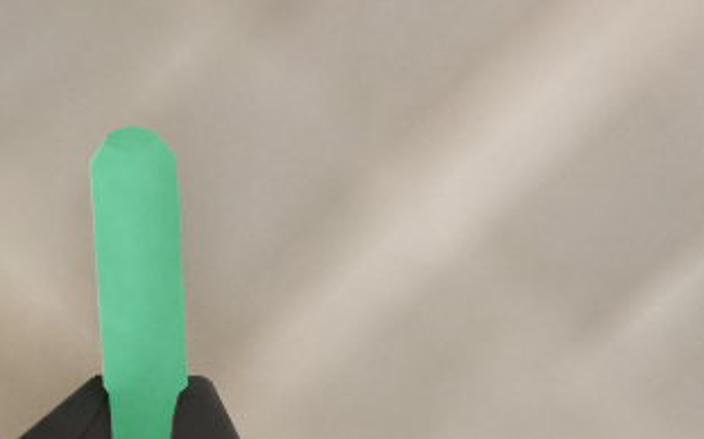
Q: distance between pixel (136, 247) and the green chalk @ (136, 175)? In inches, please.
0.3
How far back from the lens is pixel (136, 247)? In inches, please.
4.1
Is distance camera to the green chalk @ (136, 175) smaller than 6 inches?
Yes.
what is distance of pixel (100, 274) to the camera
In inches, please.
4.2
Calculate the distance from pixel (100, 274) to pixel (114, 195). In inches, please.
0.4
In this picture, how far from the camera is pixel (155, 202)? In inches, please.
4.0
